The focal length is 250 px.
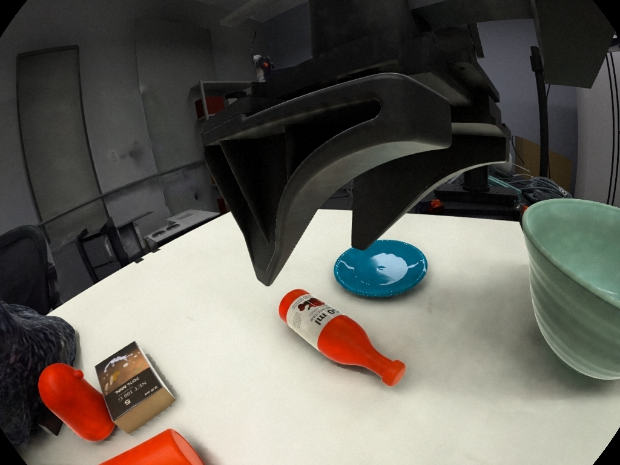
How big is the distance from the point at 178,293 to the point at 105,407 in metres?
0.183

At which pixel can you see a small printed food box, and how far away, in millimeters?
[141,394], 121 millimeters

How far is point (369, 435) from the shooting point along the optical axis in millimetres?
106

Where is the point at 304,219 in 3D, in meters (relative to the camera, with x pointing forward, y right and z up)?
(0.085, -0.002, 0.004)

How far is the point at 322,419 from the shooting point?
4.79 inches

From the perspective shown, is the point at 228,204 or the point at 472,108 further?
the point at 228,204

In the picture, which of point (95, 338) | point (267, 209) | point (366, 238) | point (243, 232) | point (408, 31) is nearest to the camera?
point (408, 31)

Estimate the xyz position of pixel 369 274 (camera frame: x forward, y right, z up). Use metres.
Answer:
(0.253, 0.062, -0.043)

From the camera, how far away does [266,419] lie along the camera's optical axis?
126 millimetres

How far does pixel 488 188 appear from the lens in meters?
0.452

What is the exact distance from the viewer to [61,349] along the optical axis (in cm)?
14.5

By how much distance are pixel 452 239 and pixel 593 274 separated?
0.188 metres

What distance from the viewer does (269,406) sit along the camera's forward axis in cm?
13.5

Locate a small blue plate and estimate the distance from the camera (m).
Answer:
[399, 261], 0.261 m

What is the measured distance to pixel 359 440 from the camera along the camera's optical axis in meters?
0.105

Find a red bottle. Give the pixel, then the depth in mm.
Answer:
(347, 338), 147 mm

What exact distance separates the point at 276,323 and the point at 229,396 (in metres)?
0.081

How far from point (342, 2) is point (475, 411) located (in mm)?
212

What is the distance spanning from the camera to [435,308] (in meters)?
0.191

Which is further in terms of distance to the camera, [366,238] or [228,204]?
[366,238]
